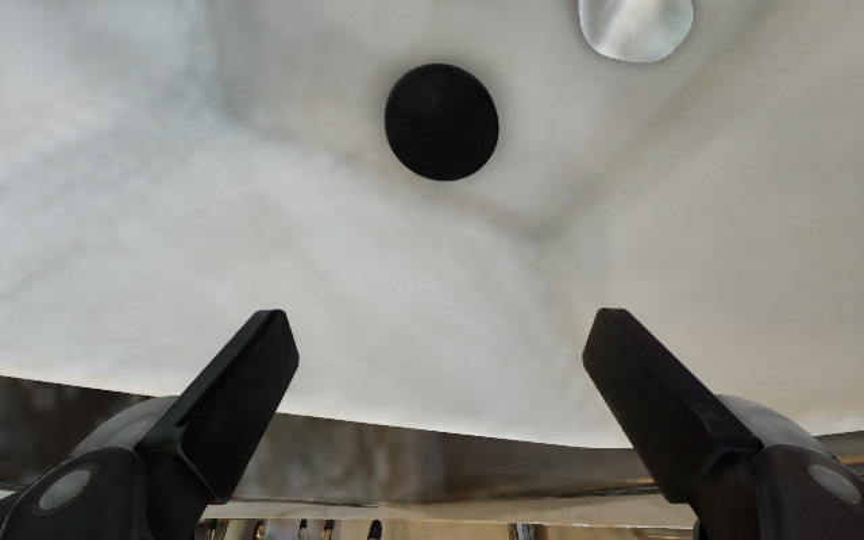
Query: gripper has to go right for the spot at [836, 74]?
A) Yes
B) No
Result: A
Query: gripper has to go right for the spot at [230, 68]?
A) Yes
B) No
Result: B
Query: gripper has to go right for the spot at [137, 65]?
A) Yes
B) No
Result: B
Query: Alignment to the sink stopper at [451, 105], two components please: lateral and vertical.
A) right 9 millimeters, down 60 millimeters
B) right 9 millimeters, up 60 millimeters
Result: B
Query: Ignoring left-right and up-down, how far ahead of the fingers along the gripper's pointing direction is the sink stopper at [451, 105]?
A) 114 millimeters
B) 58 millimeters
C) 29 millimeters
D) 15 millimeters
Result: A
Query: The spot at [230, 68] — how far ahead of the fingertips along the approach axis?
A) 221 millimeters
B) 134 millimeters
Result: B
Query: How much reach is still needed along the approach axis to get level with the spot at [137, 65]?
A) 92 millimeters
B) 57 millimeters
Result: A
